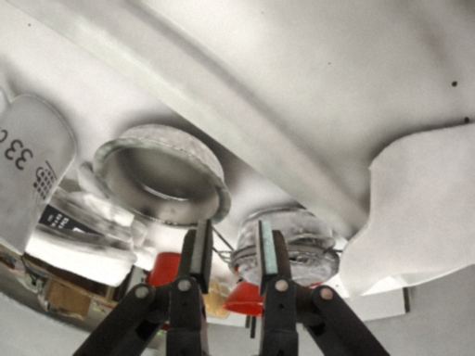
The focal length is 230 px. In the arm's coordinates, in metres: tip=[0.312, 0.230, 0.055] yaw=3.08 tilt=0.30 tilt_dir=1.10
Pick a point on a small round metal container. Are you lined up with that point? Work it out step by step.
Small round metal container: at (135, 176)
Where the gripper would land: (242, 169)
Gap right in the image ≈ -0.089 m
Gap up in the image ≈ -0.019 m
Image right, in the arm's axes = (cos(yaw), sin(yaw)) = (cos(3.08), sin(3.08)) = (-0.998, 0.062)
Image up, in the arm's axes = (-sin(yaw), cos(yaw)) = (-0.062, -0.998)
Move = gap right · image right + gap up · image up = -0.089 · (-0.998, 0.062) + (-0.019) · (-0.062, -0.998) = (0.090, 0.013) m
New position = tip + move = (0.312, 0.230) + (0.090, 0.013) = (0.402, 0.243) m
Distance to move = √(0.090² + 0.013²) = 0.091 m
Lined up (within 0.02 m)? 0.091 ≥ 0.02, so no
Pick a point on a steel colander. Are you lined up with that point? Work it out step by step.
Steel colander: at (297, 249)
Where the gripper would land: (242, 169)
Gap right in the image ≈ 0.045 m
Gap up in the image ≈ -0.035 m
Image right, in the arm's axes = (cos(yaw), sin(yaw)) = (cos(3.08), sin(3.08)) = (-0.998, 0.062)
Image up, in the arm's axes = (-sin(yaw), cos(yaw)) = (-0.062, -0.998)
Move = gap right · image right + gap up · image up = 0.045 · (-0.998, 0.062) + (-0.035) · (-0.062, -0.998) = (-0.043, 0.038) m
New position = tip + move = (0.312, 0.230) + (-0.043, 0.038) = (0.269, 0.268) m
Distance to move = √((-0.043)² + 0.038²) = 0.057 m
Lined up (within 0.02 m)? 0.057 ≥ 0.02, so no
